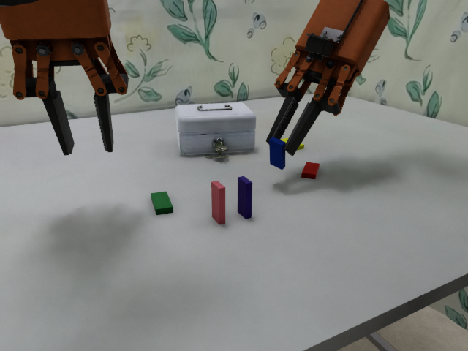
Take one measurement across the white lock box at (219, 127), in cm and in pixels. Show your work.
Real size ≈ 12.0 cm
Edges: (177, 130), (255, 126)
Size in the image = √((255 − 177)² + (130 − 126)²) = 78 px
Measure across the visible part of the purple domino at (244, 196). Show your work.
Real size ≈ 4.5 cm
Edges: (244, 177), (244, 218)
Size in the image = 218 − 177 = 41 px
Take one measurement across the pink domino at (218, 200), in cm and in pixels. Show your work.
Real size ≈ 4.5 cm
Edges: (218, 181), (218, 223)
Size in the image = 223 − 181 = 42 px
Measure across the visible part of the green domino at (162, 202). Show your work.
Real size ≈ 2.0 cm
Edges: (153, 205), (170, 200)
Size in the image = √((170 − 153)² + (205 − 200)²) = 18 px
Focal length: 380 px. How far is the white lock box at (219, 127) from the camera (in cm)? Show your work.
Depth = focal length × real size ÷ size in the image = 380 × 12.0 ÷ 78 = 58.5 cm
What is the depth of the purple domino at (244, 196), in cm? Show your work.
Depth = focal length × real size ÷ size in the image = 380 × 4.5 ÷ 41 = 41.7 cm
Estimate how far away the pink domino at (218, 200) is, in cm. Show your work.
Depth = focal length × real size ÷ size in the image = 380 × 4.5 ÷ 42 = 40.7 cm
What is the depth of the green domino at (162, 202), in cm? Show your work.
Depth = focal length × real size ÷ size in the image = 380 × 2.0 ÷ 18 = 42.2 cm
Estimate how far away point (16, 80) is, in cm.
33.7
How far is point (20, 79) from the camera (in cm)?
33.7
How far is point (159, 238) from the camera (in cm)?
37.5
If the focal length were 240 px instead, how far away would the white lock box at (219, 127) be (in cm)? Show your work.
Depth = focal length × real size ÷ size in the image = 240 × 12.0 ÷ 78 = 36.9 cm
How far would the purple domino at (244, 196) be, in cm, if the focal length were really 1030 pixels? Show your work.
Depth = focal length × real size ÷ size in the image = 1030 × 4.5 ÷ 41 = 113.0 cm
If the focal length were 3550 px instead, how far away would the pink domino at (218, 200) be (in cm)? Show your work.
Depth = focal length × real size ÷ size in the image = 3550 × 4.5 ÷ 42 = 380.4 cm
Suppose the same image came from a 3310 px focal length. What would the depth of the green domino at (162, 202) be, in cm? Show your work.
Depth = focal length × real size ÷ size in the image = 3310 × 2.0 ÷ 18 = 367.8 cm
